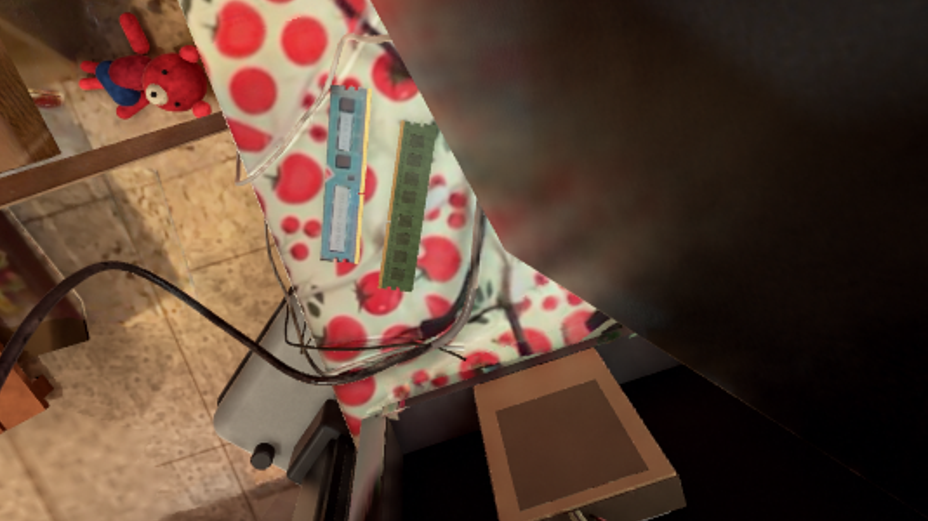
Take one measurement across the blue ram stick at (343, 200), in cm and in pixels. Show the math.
Actual size ~ 13.2 cm
Edges: (339, 262), (351, 87)
Apparent size = sqrt((351 - 339)**2 + (262 - 87)**2) = 175 px
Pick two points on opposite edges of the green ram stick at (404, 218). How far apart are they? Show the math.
Actual size ~ 13.0 cm
Edges: (394, 289), (419, 123)
Apparent size = sqrt((419 - 394)**2 + (289 - 123)**2) = 168 px
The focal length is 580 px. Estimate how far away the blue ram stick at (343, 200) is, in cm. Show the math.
Distance = focal length * actual size / apparent size = 580 * 13.2 / 175 = 43.7 cm
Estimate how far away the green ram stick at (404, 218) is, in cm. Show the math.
Distance = focal length * actual size / apparent size = 580 * 13.0 / 168 = 44.9 cm
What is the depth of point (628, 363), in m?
0.464
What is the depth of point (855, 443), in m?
0.082
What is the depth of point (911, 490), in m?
0.076
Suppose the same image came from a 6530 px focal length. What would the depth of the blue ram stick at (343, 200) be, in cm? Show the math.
Distance = focal length * actual size / apparent size = 6530 * 13.2 / 175 = 492.5 cm
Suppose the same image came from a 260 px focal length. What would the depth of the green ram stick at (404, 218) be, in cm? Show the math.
Distance = focal length * actual size / apparent size = 260 * 13.0 / 168 = 20.1 cm
